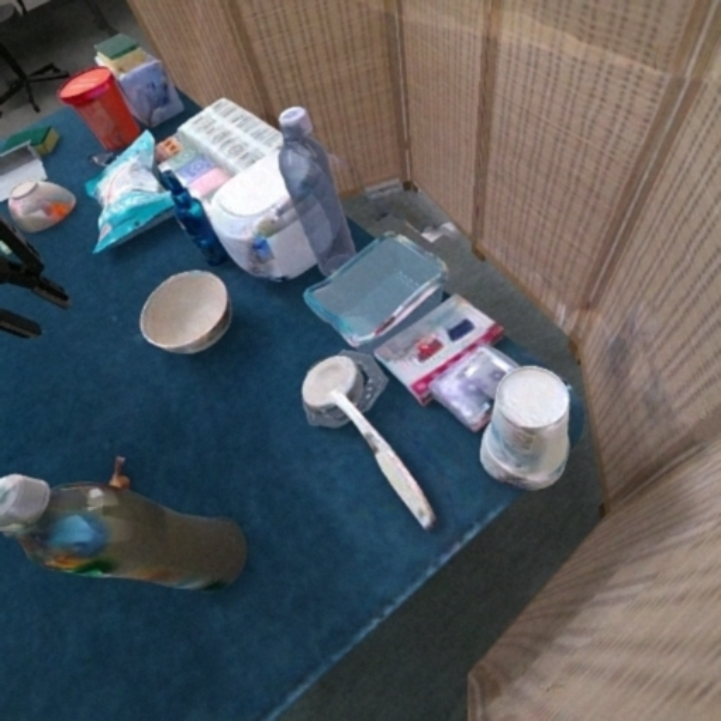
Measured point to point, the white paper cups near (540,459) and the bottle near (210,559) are 29.0 cm apart.
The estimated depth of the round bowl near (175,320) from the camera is 58.9 cm.
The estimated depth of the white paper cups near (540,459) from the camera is 35.5 cm.
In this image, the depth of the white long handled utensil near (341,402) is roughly 44.9 cm.
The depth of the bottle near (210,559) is 36.6 cm.
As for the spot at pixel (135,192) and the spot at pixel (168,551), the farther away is the spot at pixel (135,192).
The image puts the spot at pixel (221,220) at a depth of 53.0 cm.
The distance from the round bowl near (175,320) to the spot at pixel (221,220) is 15.6 cm.
